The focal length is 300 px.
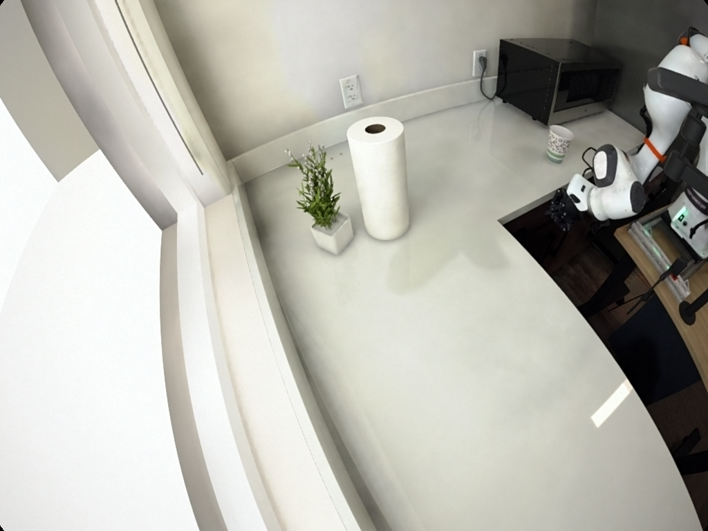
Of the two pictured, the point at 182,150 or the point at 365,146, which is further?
the point at 182,150

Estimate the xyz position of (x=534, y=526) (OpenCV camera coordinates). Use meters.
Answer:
(0.319, 0.460, 0.322)

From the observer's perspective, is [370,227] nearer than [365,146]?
No

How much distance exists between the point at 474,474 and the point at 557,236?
1048mm

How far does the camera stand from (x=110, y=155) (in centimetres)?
54.9

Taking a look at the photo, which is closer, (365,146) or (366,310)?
(365,146)

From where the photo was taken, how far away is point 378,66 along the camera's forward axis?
0.893m

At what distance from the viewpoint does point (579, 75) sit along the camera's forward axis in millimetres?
775

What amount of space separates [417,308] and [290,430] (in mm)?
354

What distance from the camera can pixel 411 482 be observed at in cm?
42.5

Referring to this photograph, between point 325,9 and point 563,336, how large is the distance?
107.5cm

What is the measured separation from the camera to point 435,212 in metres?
0.775

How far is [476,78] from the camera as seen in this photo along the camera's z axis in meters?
1.062

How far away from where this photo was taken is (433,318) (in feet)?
1.987

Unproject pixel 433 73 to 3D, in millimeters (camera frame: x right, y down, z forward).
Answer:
(311, -746, 986)

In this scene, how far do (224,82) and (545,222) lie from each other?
109.9 cm

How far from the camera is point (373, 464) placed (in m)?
0.456
